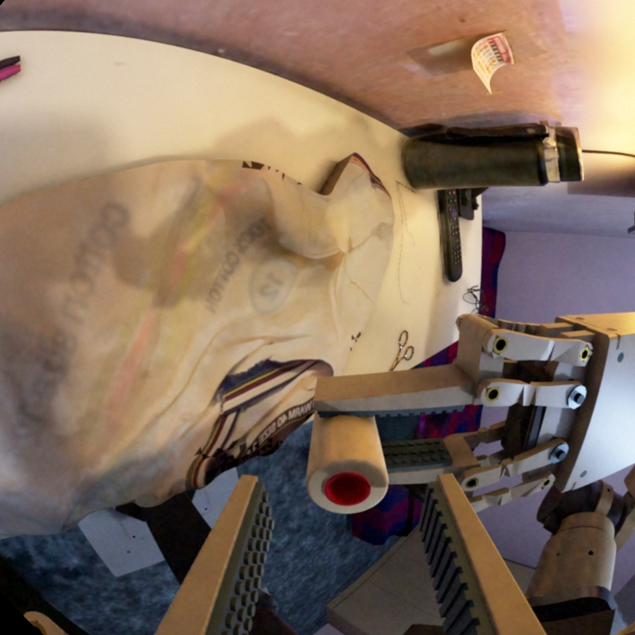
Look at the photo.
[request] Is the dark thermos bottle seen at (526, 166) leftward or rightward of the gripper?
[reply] right
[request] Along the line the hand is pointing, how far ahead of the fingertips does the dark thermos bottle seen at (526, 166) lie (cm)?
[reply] 26.4 cm
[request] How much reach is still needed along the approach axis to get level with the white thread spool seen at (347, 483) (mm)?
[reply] 19 mm
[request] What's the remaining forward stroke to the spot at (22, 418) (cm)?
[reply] 3.5 cm
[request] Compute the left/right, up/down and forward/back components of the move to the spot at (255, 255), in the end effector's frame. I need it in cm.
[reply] 7.6 cm to the left, 6.1 cm up and 20.0 cm forward
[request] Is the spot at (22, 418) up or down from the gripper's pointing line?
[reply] down
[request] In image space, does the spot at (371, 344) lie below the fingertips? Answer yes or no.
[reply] no
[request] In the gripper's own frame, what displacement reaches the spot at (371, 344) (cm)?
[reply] 3.8 cm to the right, 6.0 cm down and 33.0 cm forward
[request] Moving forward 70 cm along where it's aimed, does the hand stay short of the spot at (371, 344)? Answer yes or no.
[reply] no
